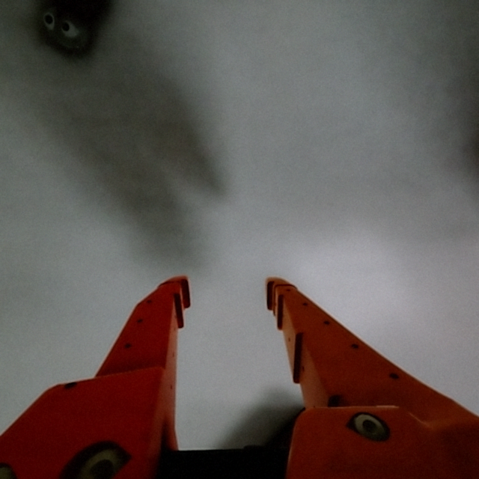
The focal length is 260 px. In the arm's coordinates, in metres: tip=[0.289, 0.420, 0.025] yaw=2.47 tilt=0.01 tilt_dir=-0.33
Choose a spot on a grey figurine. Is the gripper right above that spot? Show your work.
Grey figurine: pixel (67, 26)
Where the gripper would land: (234, 243)
Gap right in the image ≈ -0.065 m
Gap up in the image ≈ 0.096 m
Image right, in the arm's axes = (cos(yaw), sin(yaw)) = (cos(2.47), sin(2.47)) = (-0.783, 0.622)
Image up, in the arm's axes = (-sin(yaw), cos(yaw)) = (-0.622, -0.783)
Move = gap right × image right + gap up × image up = -0.065 × (-0.783, 0.622) + 0.096 × (-0.622, -0.783) = (-0.009, -0.116) m
Target = tip + move = (0.289, 0.420) + (-0.009, -0.116) = (0.280, 0.304) m
Length of the move = √((-0.009)² + (-0.116)²) = 0.116 m
Lined up (within 0.02 m)? 0.116 ≥ 0.02, so no
